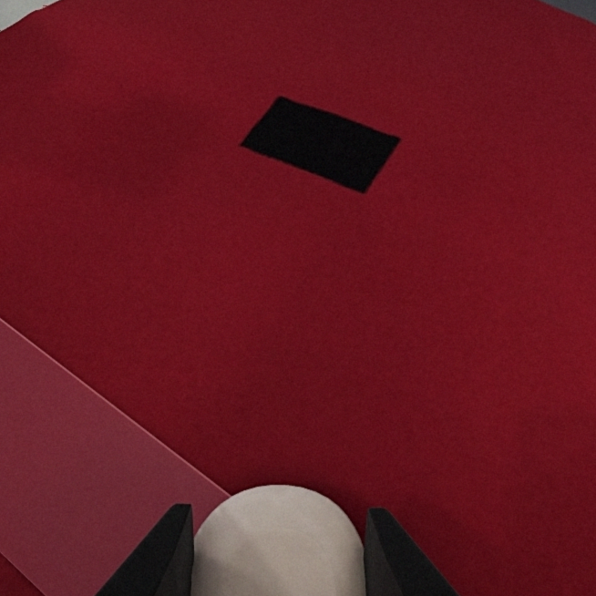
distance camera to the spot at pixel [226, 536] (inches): 4
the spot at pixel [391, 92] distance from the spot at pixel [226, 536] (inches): 6
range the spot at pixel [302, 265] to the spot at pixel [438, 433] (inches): 2
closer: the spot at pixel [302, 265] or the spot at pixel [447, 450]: spot at pixel [447, 450]
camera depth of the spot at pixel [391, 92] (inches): 8
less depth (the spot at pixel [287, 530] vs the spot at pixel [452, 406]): spot at pixel [287, 530]
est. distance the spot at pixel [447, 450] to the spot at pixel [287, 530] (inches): 2
